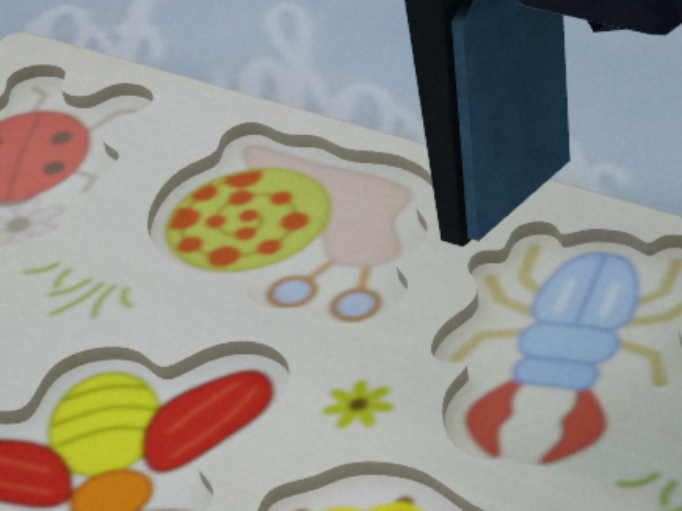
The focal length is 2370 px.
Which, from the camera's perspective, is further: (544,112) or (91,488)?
(91,488)

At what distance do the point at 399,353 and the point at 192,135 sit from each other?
0.093 metres

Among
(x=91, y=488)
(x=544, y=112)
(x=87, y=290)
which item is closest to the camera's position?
(x=544, y=112)

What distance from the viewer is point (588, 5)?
0.291m

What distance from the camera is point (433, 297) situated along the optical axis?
46.4 cm

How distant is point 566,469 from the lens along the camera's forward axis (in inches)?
16.54

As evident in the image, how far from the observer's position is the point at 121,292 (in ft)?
1.576

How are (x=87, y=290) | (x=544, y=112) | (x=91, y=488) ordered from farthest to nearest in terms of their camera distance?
1. (x=87, y=290)
2. (x=91, y=488)
3. (x=544, y=112)

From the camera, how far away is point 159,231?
1.643ft

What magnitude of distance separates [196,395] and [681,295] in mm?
96

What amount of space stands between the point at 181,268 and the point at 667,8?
21.4 centimetres

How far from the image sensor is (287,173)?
20.10 inches

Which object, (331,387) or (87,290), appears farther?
(87,290)

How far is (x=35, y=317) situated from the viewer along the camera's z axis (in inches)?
18.82

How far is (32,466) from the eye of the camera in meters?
0.447

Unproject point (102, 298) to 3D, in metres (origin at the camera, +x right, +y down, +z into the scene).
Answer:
(-0.048, 0.009, 0.480)

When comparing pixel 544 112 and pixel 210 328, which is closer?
pixel 544 112

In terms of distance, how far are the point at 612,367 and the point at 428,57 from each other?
10.9cm

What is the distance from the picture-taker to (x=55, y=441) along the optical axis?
1.483ft

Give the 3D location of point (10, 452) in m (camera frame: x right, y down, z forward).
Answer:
(-0.063, 0.037, 0.451)

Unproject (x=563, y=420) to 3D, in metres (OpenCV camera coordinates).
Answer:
(0.041, 0.030, 0.435)

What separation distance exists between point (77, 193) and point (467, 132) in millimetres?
173

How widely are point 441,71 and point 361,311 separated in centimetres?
12.0
